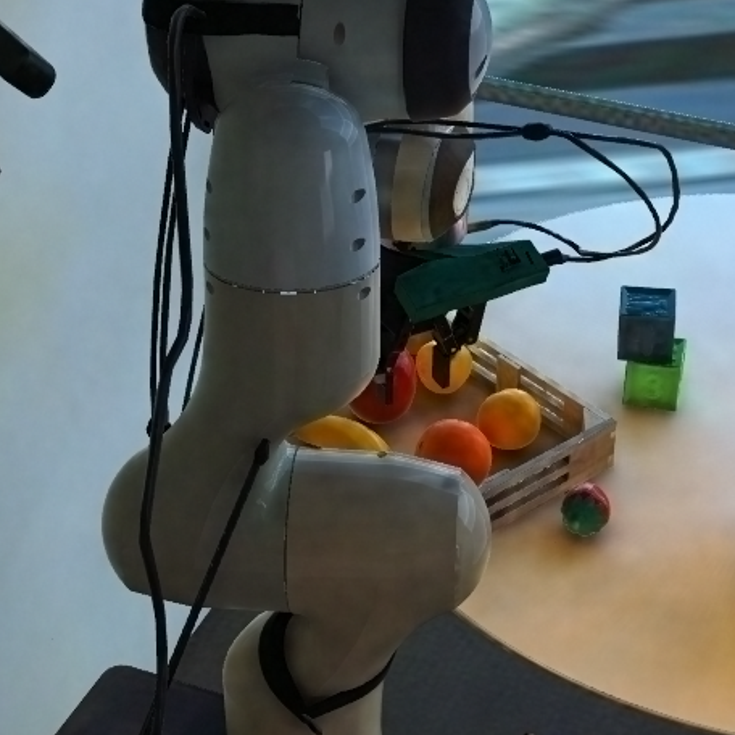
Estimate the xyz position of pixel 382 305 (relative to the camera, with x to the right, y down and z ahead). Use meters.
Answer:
(0.014, -0.055, 1.823)

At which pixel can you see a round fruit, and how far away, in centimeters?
[503,421], 196.6 centimeters

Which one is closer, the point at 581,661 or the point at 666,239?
the point at 581,661

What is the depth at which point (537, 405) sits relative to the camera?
198.8 cm

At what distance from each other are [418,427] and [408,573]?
0.734 meters

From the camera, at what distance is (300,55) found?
1245mm

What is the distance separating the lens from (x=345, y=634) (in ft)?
4.370

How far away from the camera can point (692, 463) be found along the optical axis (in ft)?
6.538

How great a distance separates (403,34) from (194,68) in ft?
0.429

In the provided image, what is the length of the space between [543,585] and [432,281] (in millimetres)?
309

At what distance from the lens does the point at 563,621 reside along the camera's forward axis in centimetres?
180.4

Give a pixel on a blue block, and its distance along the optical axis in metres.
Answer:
(651,307), 2.022 metres

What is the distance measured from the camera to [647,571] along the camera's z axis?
73.22 inches

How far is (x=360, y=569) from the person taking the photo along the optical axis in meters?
1.299

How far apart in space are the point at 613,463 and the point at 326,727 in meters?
0.675

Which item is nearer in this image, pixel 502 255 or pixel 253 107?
pixel 253 107

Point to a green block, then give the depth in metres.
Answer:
(655, 377), 2.045 metres

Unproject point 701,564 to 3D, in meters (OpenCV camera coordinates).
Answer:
(0.305, 0.180, 1.867)

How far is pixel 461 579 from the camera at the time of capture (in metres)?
1.310

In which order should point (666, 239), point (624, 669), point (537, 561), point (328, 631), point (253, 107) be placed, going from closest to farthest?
point (253, 107)
point (328, 631)
point (624, 669)
point (537, 561)
point (666, 239)
